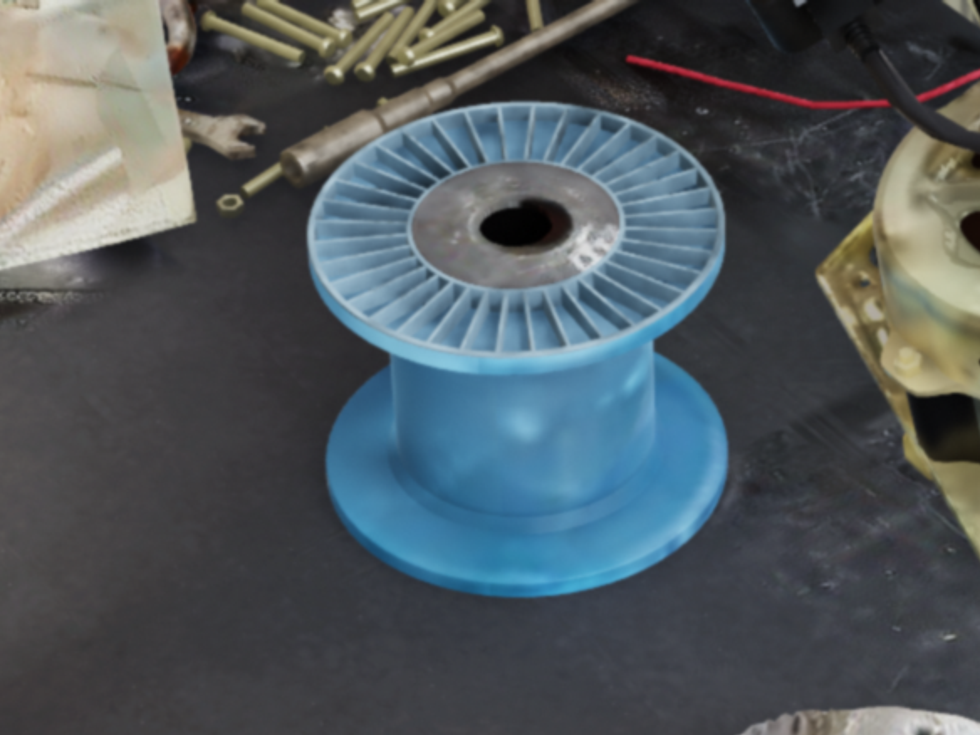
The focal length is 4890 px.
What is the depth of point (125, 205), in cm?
159.5
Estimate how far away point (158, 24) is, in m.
1.63
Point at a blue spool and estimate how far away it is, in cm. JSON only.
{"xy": [541, 356], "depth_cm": 140.9}
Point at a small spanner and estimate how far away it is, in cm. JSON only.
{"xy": [217, 133], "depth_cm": 164.6}
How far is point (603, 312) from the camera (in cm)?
142.9
